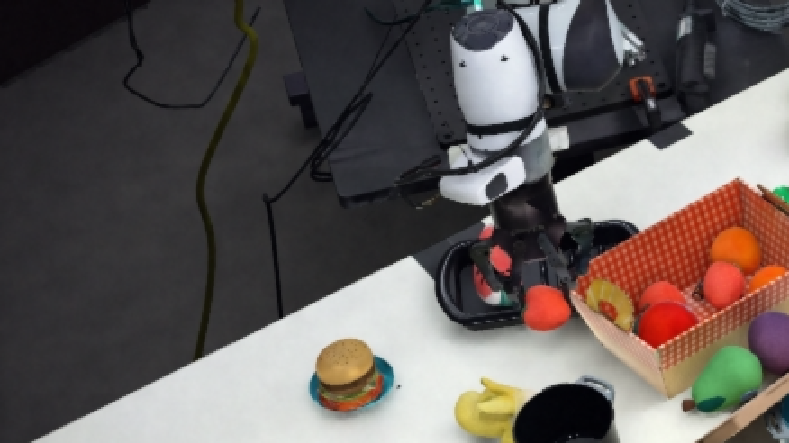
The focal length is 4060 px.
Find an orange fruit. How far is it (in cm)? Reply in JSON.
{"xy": [735, 240], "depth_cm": 474.7}
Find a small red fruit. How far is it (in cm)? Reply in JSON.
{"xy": [541, 308], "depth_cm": 446.8}
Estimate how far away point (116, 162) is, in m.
6.355
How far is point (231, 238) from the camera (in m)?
6.180
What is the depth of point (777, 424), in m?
4.470
